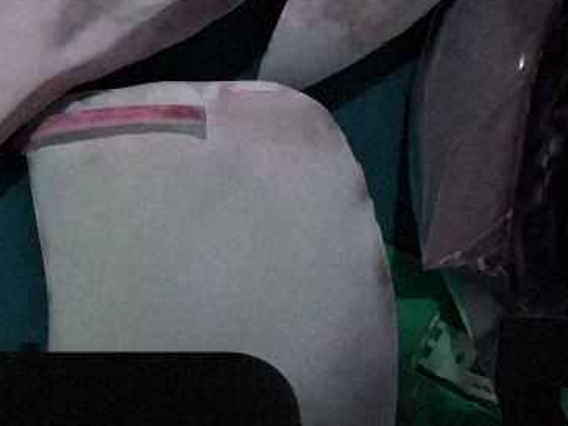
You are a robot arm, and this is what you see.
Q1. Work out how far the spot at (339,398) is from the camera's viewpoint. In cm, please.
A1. 17.1 cm

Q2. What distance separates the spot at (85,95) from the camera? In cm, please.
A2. 16.4 cm

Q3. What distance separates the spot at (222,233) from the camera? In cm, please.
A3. 17.6 cm

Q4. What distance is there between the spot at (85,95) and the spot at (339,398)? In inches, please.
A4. 3.0 in

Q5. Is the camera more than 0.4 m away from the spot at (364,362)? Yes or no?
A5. no

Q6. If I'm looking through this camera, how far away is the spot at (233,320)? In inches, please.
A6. 6.8 in

